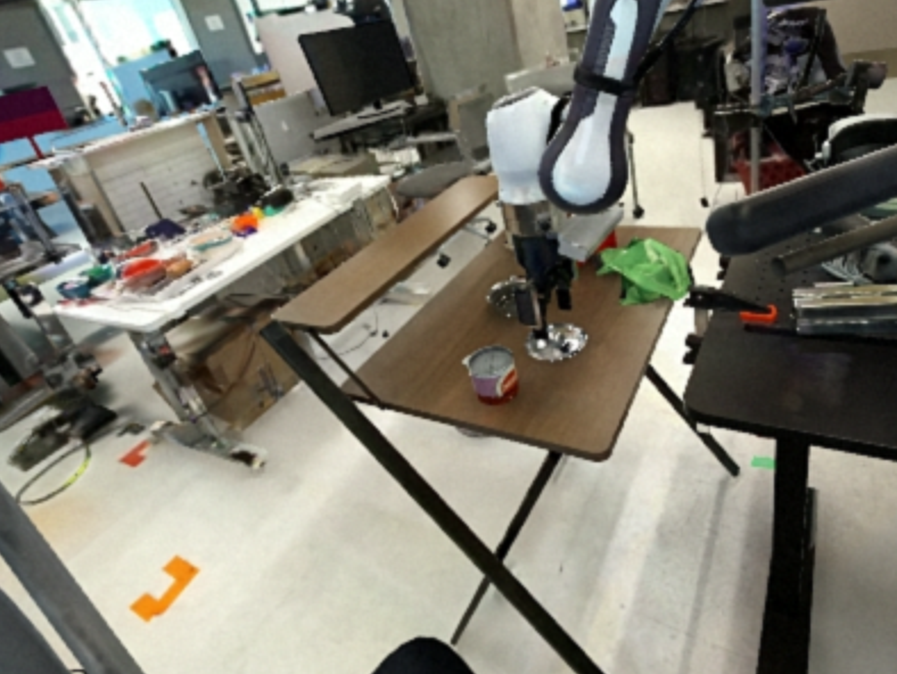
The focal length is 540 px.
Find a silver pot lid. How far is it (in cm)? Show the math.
Location: (552, 349)
Edge pixels: (526, 341), (585, 341)
Apparent size = 585 − 526 = 59 px
Actual size ≈ 9.3 cm
Depth = focal length × actual size / apparent size = 540 × 9.3 / 59 = 85.1 cm
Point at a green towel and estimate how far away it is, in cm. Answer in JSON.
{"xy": [645, 283], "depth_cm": 88.1}
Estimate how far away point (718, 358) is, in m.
0.640
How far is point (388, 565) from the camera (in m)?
1.362
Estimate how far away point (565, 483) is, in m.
1.473
